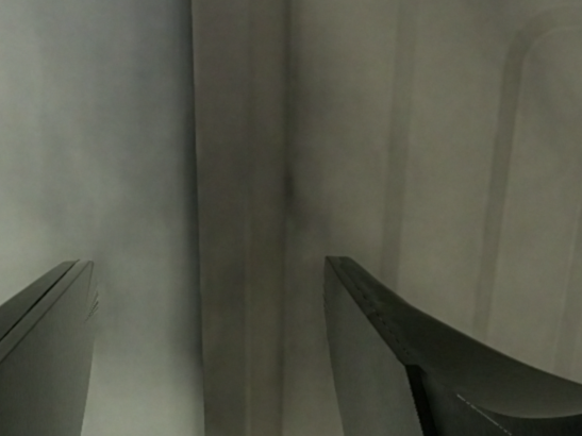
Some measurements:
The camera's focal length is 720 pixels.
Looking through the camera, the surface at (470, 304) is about 17.1cm away.
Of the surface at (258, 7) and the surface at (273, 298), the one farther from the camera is the surface at (273, 298).
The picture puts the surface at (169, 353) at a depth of 17.3cm.
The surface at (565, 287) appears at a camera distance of 17.3cm.
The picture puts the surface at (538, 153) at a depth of 15.9cm.
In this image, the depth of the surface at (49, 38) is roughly 14.2cm.
